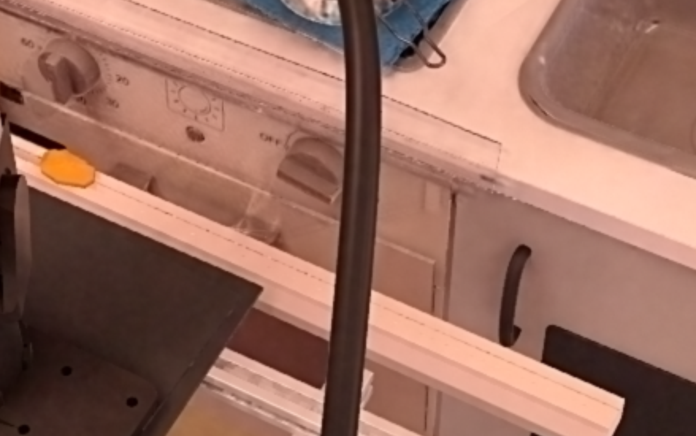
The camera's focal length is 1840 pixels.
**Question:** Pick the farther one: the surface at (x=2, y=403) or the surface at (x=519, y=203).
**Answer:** The surface at (x=519, y=203).

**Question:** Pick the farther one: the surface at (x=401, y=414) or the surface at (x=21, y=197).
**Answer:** The surface at (x=401, y=414).

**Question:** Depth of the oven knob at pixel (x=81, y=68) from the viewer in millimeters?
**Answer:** 1167 mm.

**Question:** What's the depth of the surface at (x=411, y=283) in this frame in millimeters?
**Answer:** 1181 mm.

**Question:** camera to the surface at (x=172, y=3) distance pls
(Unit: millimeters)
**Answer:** 1135 mm.

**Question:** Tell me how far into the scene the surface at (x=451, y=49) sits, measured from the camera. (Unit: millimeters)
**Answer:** 1110 mm.

